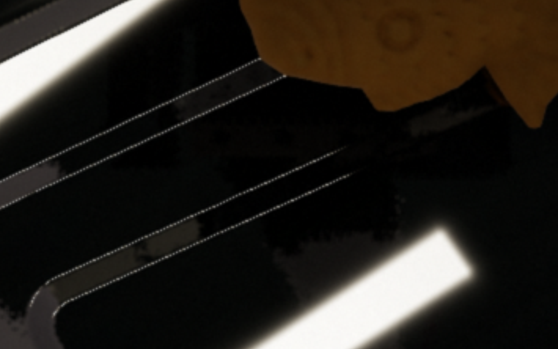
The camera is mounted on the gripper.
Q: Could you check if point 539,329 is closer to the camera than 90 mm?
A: nope
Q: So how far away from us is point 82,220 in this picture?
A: 186 mm
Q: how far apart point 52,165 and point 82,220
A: 11 mm
